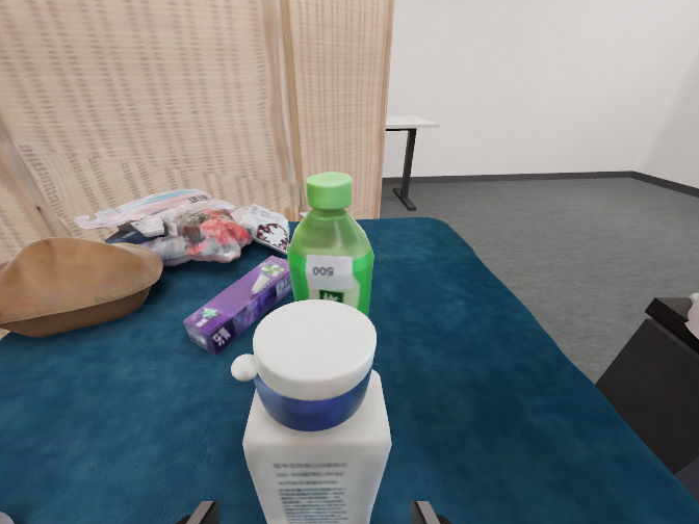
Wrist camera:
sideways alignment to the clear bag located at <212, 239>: left 0.176 metres
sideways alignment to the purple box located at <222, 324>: left 0.122 metres
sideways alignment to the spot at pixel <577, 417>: right 0.246 metres
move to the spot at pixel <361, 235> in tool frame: right 0.028 metres, up 0.147 metres and forward 0.054 metres
